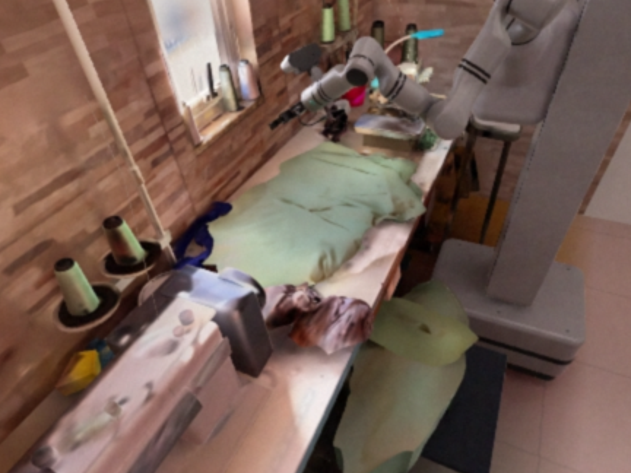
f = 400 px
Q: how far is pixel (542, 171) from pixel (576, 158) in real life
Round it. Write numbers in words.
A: three inches
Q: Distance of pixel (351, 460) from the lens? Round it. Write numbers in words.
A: thirty inches
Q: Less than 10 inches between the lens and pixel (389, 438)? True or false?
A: false
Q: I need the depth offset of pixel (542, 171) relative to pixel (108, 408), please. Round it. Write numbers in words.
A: twenty-two inches
